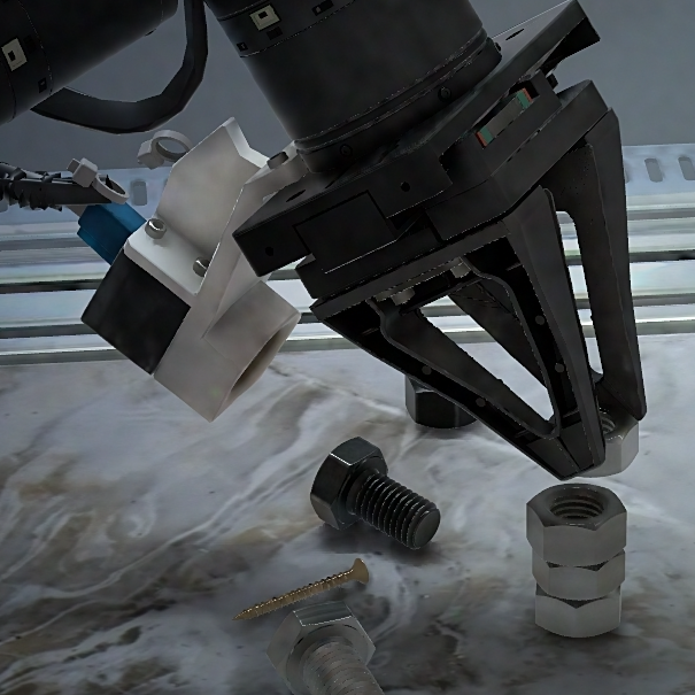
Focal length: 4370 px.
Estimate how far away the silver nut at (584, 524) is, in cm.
113.6
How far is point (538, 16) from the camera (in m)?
1.139
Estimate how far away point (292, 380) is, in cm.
127.0
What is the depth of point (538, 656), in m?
1.133
